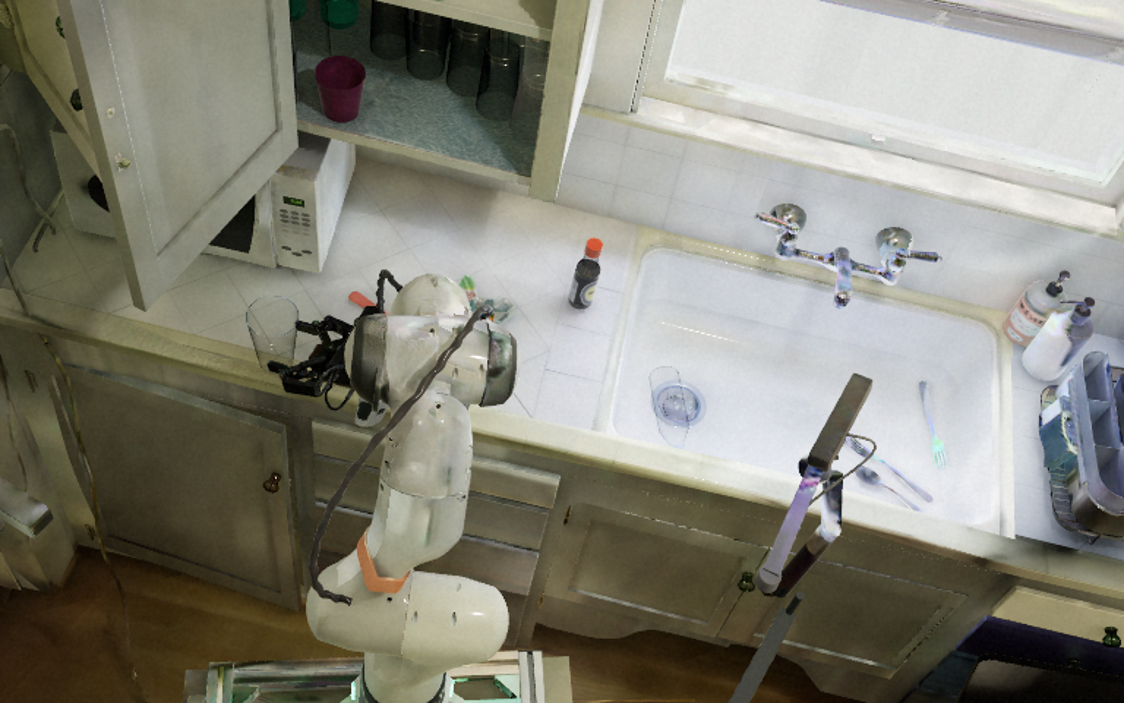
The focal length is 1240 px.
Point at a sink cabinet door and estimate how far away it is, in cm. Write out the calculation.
Position in the image: (600, 564)
Edge pixels: (557, 546), (741, 592)
Size in the image = sqrt((741 - 557)^2 + (592 - 546)^2) = 190 px
Real size: about 37.4 cm
Distance = focal length * real size / size in the image = 1240 * 37.4 / 190 = 244.1 cm
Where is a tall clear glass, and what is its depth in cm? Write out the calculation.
Position in the image: (268, 322)
Edge pixels: (250, 335), (297, 335)
Size in the image = 297 - 250 = 47 px
Real size: about 7.5 cm
Distance = focal length * real size / size in the image = 1240 * 7.5 / 47 = 197.9 cm
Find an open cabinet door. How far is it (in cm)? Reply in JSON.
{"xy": [207, 78], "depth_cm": 167.4}
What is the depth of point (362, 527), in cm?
250.2
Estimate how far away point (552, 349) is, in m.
2.263
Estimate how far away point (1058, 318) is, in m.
2.274
